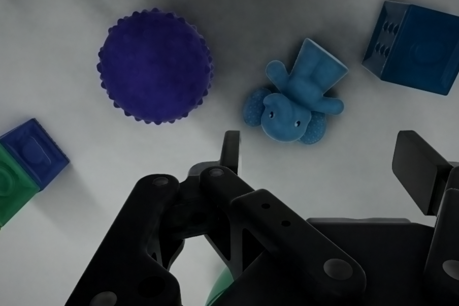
- Width of the purple ball located at (159, 49) greater than 0.05 m? Reply YES or NO.
- YES
